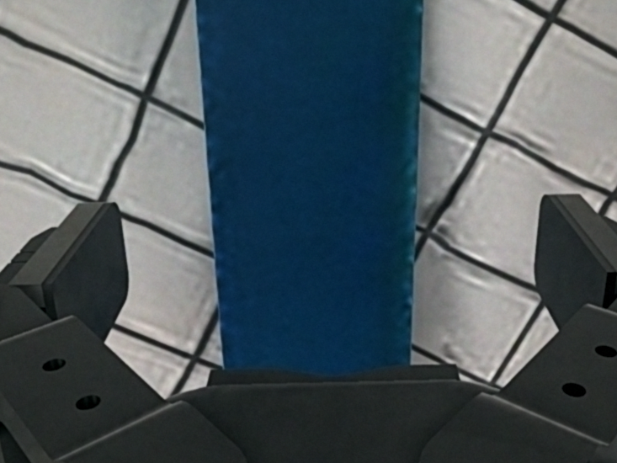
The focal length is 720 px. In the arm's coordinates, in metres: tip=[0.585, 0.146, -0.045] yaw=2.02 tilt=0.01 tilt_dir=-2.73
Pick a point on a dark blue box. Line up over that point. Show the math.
Dark blue box: at (337, 6)
Going straight down, the gripper lands at: (332, 180)
Error right in the image ≈ 0.003 m
Error up in the image ≈ 0.043 m
Image right, in the arm's axes = (cos(yaw), sin(yaw)) = (cos(2.02), sin(2.02)) = (-0.434, 0.901)
Image up, in the arm's axes = (-sin(yaw), cos(yaw)) = (-0.901, -0.434)
Move = error right × image right + error up × image up = 0.003 × (-0.434, 0.901) + 0.043 × (-0.901, -0.434) = (-0.040, -0.016) m
Goal = tip + move = (0.585, 0.146) + (-0.040, -0.016) = (0.545, 0.130) m
Length of the move = √((-0.040)² + (-0.016)²) = 0.043 m
Already lined up (within 0.02 m)? 0.043 ≥ 0.02, so no
